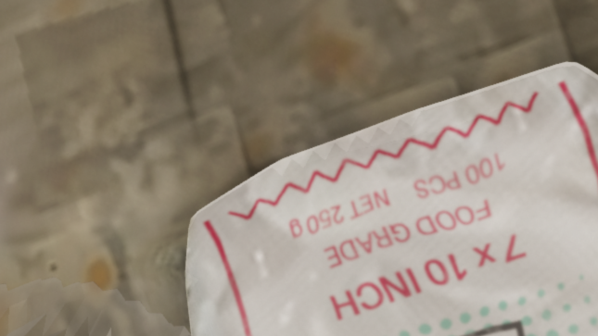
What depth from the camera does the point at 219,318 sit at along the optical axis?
1.616ft

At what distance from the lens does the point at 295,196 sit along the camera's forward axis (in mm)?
497

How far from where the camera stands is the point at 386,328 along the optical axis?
48.0 centimetres

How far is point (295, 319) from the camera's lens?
19.16 inches

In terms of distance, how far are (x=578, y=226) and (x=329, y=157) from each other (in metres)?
0.089

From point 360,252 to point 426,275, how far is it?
0.024 meters

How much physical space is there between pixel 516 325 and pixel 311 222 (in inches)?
3.10

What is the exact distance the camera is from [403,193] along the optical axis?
0.492 meters

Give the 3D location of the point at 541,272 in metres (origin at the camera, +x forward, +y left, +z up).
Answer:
(0.476, -0.081, -0.035)

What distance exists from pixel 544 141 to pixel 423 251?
5.6 cm

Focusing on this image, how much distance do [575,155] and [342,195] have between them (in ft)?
0.264

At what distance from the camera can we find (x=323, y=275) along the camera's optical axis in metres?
0.489

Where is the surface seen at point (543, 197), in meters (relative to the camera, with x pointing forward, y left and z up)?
(0.481, -0.083, -0.010)

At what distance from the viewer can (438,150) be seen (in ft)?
1.615

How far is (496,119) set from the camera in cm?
49.0

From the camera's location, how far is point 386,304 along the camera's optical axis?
483mm

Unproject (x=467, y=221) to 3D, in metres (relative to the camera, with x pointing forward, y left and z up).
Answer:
(0.485, -0.057, -0.018)
